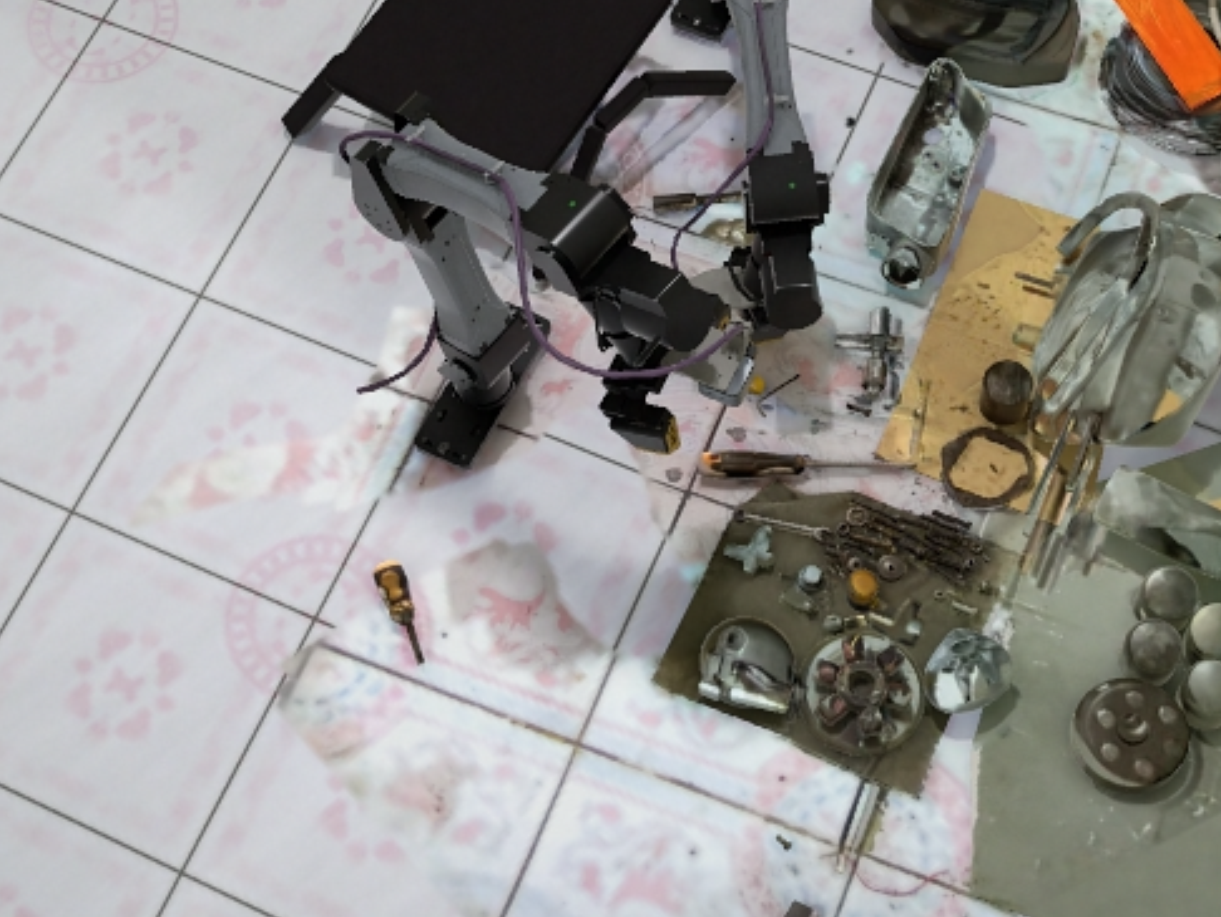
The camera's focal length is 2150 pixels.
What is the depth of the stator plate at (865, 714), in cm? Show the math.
True span ≈ 12.3 cm
Opposite edges: (860, 630), (860, 755)
Span in pixels = 755 - 630 = 125 px
Distance = focal length * true span / span in pixels = 2150 * 12.3 / 125 = 211.6 cm
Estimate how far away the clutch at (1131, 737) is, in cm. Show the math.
True span ≈ 11.2 cm
Opposite edges: (1075, 709), (1183, 763)
Span in pixels = sqrt((1183 - 1075)^2 + (763 - 709)^2) = 121 px
Distance = focal length * true span / span in pixels = 2150 * 11.2 / 121 = 199.0 cm
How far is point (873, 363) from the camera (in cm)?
231.3
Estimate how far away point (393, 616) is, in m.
2.210
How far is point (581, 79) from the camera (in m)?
2.355
